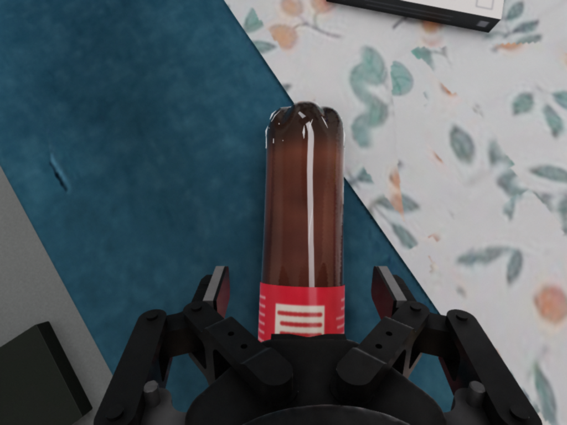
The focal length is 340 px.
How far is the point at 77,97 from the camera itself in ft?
0.939

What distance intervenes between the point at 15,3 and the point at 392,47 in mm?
333

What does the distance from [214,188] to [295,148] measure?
88mm

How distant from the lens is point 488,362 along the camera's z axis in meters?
0.124

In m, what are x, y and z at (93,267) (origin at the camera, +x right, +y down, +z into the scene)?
(-0.152, 0.044, 0.269)

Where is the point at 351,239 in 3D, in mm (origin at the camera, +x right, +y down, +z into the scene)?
(55, 22, 271)

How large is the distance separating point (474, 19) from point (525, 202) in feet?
0.512

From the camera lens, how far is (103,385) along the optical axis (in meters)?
0.939

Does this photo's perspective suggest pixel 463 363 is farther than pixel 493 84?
No

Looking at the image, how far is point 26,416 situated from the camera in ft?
2.896

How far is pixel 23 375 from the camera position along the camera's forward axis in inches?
35.23

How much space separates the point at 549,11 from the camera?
0.959 ft

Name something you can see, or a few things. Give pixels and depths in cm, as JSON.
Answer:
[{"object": "cola bottle", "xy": [302, 161], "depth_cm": 22.0}]

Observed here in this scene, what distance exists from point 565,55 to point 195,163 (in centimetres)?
32.7

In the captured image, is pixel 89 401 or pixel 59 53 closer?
pixel 59 53

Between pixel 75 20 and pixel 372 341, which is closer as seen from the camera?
pixel 372 341

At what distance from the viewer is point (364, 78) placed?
28.4 centimetres

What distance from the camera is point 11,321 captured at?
0.960 meters
